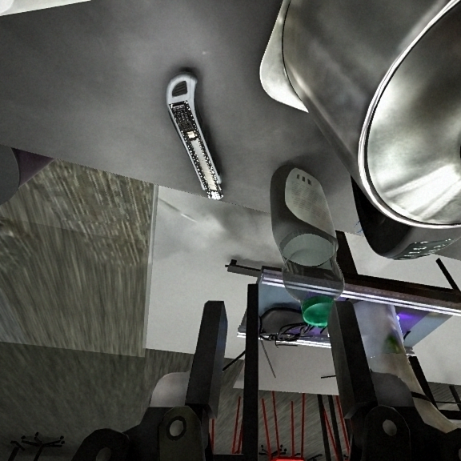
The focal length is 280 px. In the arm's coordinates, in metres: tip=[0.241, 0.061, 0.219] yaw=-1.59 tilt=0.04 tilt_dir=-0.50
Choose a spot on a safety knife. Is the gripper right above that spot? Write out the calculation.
Safety knife: pixel (191, 134)
Going straight down, the gripper lands at: (266, 97)
Error right in the picture ≈ -0.091 m
Error up in the picture ≈ -0.036 m
Picture right, in the arm's axes = (cos(yaw), sin(yaw)) = (cos(-1.59), sin(-1.59)) = (-0.019, -1.000)
Picture up, in the arm's axes = (-sin(yaw), cos(yaw)) = (1.000, -0.019)
Move = error right * picture right + error up * picture up = -0.091 * (-0.019, -1.000) + (-0.036) * (1.000, -0.019) = (-0.034, 0.092) m
New position = tip + move = (0.241, 0.061) + (-0.034, 0.092) = (0.207, 0.153) m
Distance to move = sqrt((-0.034)^2 + 0.092^2) = 0.098 m
Lined up (within 0.02 m)? 0.098 >= 0.02, so no
